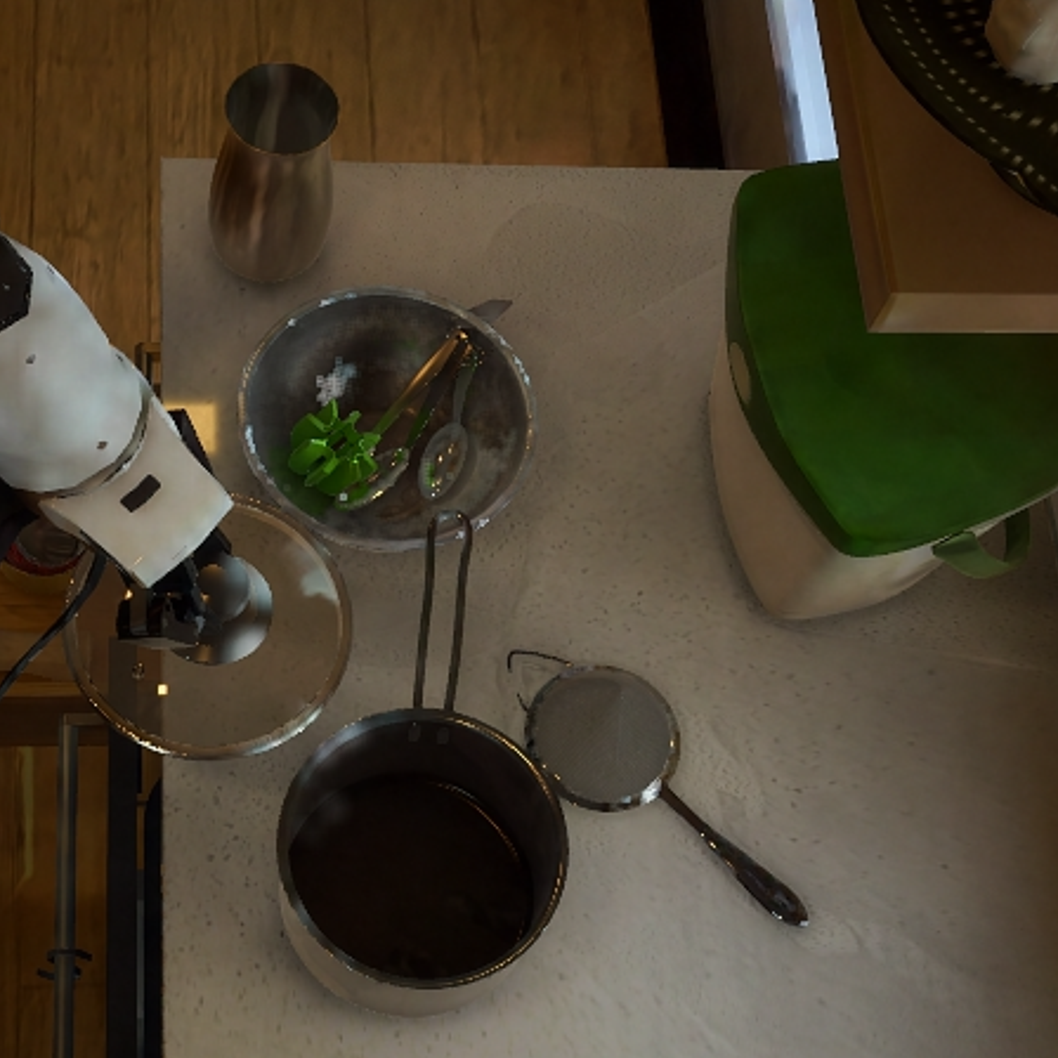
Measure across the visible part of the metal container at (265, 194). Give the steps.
Actual size ≈ 8.0 cm
Edges: (214, 167), (332, 175)
Size in pixels = √((332 - 214)² + (175 - 167)²) = 118 px
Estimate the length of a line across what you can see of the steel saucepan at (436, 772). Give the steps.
Actual size ≈ 15.0 cm
Edges: (347, 725), (569, 844)
Size in pixels = √((569 - 347)² + (844 - 725)²) = 252 px
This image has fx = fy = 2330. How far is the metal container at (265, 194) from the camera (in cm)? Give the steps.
Depth = focal length · actual size / size in pixels = 2330 · 8.0 / 118 = 158.0 cm
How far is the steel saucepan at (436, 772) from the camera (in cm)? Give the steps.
Depth = focal length · actual size / size in pixels = 2330 · 15.0 / 252 = 138.7 cm
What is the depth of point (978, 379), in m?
1.420
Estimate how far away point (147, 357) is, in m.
1.702
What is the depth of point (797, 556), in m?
1.467
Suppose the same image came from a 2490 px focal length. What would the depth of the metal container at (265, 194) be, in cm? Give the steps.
Depth = focal length · actual size / size in pixels = 2490 · 8.0 / 118 = 168.8 cm
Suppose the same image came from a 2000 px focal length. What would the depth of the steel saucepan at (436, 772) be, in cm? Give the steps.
Depth = focal length · actual size / size in pixels = 2000 · 15.0 / 252 = 119.0 cm
